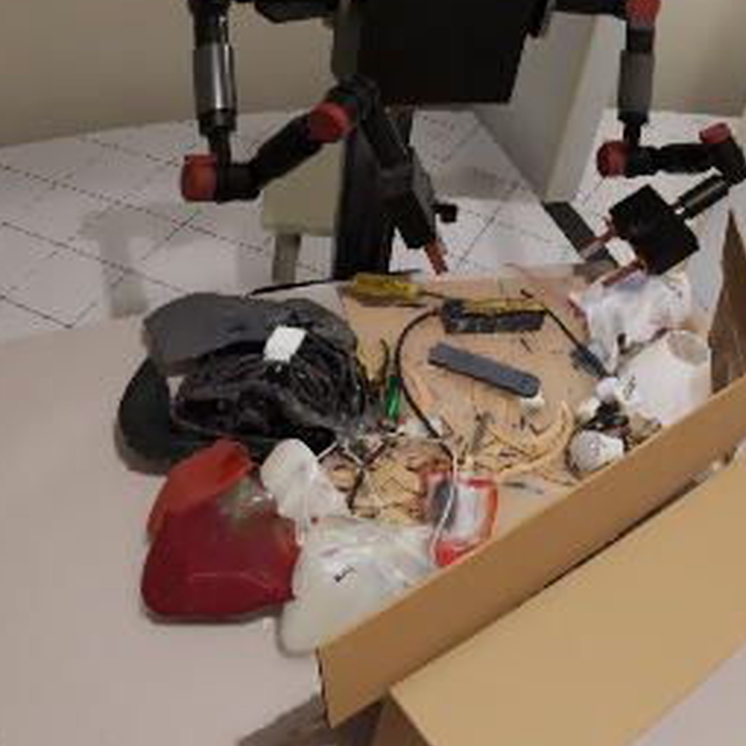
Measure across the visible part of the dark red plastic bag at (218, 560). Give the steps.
Real span ≈ 20.5 cm
Opposite edges: (143, 601), (295, 520)
Span in pixels = √((295 - 143)² + (601 - 520)²) = 172 px
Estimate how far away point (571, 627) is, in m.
0.710
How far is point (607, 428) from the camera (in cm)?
114.2
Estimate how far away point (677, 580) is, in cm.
76.2
